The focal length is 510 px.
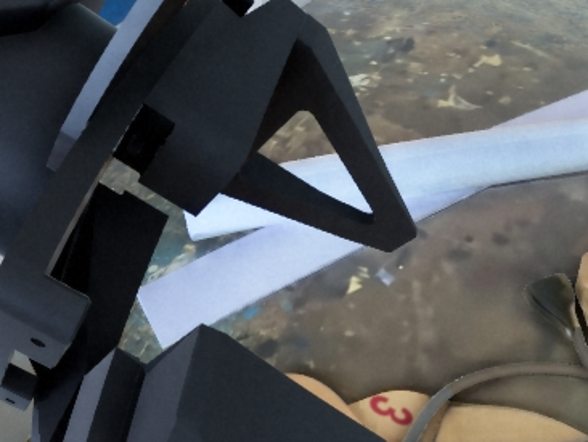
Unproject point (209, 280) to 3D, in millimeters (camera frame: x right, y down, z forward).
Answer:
(-57, 39, 335)

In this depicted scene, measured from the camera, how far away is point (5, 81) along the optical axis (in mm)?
78

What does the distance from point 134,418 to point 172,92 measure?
0.06 metres

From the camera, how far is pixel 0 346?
7.0cm

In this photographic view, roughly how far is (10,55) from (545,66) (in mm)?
528

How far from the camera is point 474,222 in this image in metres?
0.34

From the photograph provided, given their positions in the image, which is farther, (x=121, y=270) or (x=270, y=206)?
(x=270, y=206)

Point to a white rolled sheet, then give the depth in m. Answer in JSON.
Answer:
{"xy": [439, 163], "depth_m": 0.334}

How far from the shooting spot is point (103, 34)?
93mm

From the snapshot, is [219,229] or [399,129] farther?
[399,129]

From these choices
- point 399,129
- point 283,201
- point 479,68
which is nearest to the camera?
point 283,201

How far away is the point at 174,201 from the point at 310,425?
0.05 meters

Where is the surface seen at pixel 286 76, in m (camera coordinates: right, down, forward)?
(-0.003, -0.039, 0.134)

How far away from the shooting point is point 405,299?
0.31m

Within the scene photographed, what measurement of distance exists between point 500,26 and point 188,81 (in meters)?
0.57

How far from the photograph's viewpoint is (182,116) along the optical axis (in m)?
0.09

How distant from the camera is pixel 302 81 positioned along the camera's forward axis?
0.440 feet

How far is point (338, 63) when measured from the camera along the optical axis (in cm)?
14.1
